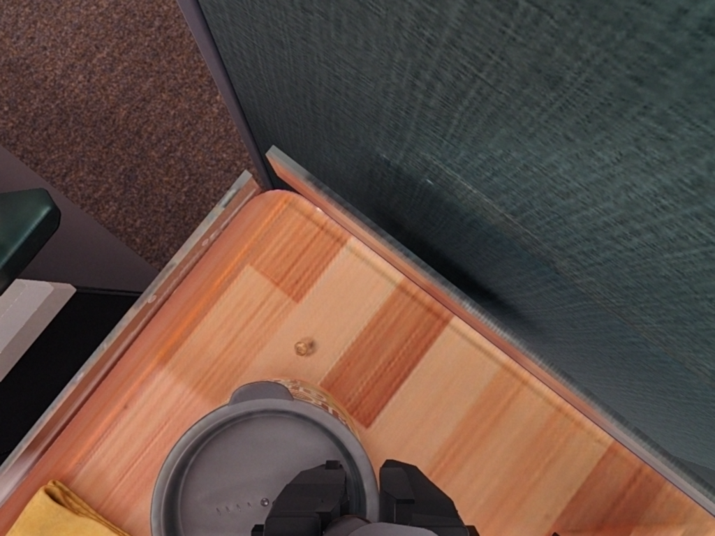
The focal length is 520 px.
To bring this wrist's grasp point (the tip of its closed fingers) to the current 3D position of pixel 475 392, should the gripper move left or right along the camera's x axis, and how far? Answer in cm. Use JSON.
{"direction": "right", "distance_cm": 5.2}

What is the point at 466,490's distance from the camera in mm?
228

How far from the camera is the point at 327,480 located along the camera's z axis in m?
0.135

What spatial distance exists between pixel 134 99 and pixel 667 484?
814mm

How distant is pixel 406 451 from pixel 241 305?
9.9 cm

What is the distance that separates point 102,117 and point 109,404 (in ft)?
2.239

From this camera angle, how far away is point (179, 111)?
785 mm

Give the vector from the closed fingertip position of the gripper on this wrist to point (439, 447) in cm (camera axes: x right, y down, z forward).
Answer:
(3.5, 0.8, 7.3)

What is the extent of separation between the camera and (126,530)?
0.226 meters

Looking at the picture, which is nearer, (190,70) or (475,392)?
(475,392)

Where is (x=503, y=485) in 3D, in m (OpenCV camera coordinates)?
(0.065, 0.096, 0.229)

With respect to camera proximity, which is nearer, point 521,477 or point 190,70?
point 521,477

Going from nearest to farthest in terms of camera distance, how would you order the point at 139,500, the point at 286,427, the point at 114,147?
the point at 286,427 < the point at 139,500 < the point at 114,147

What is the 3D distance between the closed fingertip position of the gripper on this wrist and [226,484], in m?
0.041

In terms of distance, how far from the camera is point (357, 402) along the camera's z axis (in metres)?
0.231

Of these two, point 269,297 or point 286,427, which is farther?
point 269,297

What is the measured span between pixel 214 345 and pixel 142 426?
0.048 m

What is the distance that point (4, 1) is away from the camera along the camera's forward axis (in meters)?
0.799

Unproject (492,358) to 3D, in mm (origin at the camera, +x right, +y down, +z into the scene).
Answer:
(61, 41, 233)

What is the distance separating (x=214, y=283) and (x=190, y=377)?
4.3cm

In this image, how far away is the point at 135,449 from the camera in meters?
0.229

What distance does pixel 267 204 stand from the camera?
23.9cm

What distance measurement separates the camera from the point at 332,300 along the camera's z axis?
0.235 metres

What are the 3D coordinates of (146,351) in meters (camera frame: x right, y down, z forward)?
(-0.095, 0.038, 0.233)

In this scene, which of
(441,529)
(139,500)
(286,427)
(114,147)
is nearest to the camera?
(441,529)

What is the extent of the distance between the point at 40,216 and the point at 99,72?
62.0 cm

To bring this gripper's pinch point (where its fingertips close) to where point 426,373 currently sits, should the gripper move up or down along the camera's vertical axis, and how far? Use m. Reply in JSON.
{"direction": "up", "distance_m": 0.024}
